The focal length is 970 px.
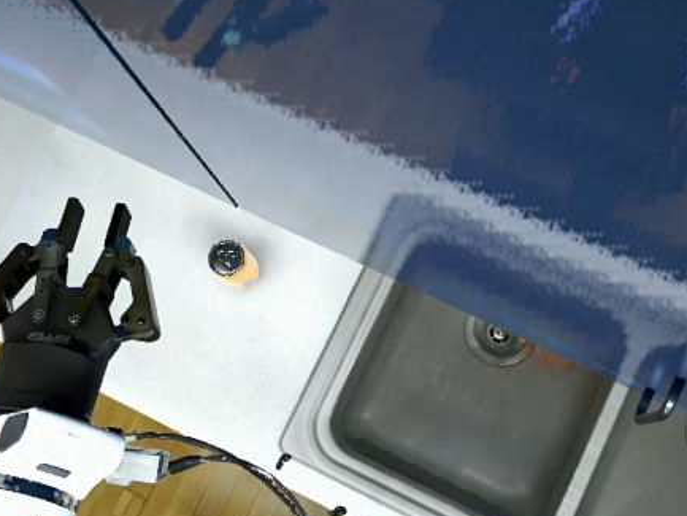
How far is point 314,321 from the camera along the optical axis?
4.806ft

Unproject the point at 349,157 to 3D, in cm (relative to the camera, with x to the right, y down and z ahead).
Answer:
(0.4, -5.6, 54.7)

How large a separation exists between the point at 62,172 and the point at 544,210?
1.223m

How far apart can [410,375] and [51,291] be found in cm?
93.3

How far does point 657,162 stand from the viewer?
1.142 ft

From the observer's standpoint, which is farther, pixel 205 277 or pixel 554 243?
pixel 205 277

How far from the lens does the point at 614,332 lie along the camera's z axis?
656 mm

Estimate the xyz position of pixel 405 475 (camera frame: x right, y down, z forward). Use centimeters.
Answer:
(9.6, 33.7, 149.7)

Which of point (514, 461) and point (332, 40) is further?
point (514, 461)

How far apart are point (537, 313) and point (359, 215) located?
0.510ft

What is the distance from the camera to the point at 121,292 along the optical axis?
1504 millimetres

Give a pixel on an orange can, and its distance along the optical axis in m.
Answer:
[226,253], 1.393 m

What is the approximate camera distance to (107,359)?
690 millimetres

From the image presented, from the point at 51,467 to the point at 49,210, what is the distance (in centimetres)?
100.4

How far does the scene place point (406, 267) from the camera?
794mm

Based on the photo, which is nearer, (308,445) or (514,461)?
(308,445)

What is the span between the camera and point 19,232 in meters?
1.541

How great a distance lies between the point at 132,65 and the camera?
582 mm
